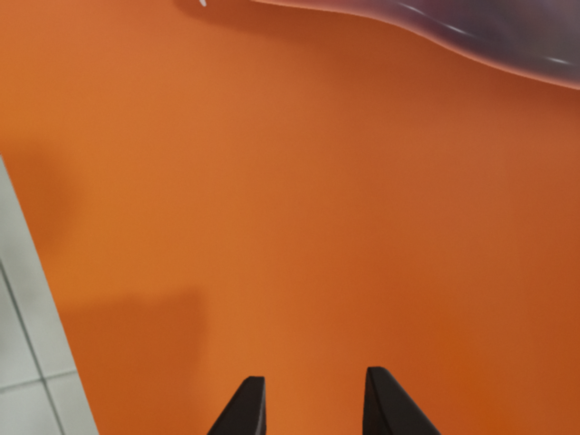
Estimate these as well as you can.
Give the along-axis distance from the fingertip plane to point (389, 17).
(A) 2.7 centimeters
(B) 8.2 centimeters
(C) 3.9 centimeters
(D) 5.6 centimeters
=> B
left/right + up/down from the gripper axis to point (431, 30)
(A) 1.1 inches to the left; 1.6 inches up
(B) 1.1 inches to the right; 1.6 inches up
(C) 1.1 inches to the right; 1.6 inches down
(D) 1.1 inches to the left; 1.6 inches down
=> B
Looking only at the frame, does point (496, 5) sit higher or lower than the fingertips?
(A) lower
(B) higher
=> B
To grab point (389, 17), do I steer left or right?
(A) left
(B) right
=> B
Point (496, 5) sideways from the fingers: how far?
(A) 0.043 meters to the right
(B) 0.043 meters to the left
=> A
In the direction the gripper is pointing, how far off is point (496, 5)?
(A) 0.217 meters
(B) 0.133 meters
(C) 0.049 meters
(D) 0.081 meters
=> D
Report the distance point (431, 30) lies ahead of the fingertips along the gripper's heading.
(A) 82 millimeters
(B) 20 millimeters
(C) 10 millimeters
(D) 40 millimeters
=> A
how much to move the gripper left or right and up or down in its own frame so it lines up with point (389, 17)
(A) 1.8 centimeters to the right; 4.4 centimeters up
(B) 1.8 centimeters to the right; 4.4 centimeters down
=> A
